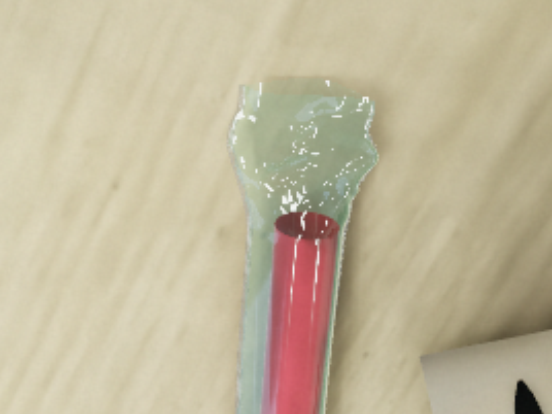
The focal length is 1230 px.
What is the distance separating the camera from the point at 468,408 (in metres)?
0.227

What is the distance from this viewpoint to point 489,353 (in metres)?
0.240

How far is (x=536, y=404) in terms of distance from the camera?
222 mm

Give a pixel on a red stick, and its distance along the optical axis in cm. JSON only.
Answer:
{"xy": [322, 126], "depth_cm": 21.4}

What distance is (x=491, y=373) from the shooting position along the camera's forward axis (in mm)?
234

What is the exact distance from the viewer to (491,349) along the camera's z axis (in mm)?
241
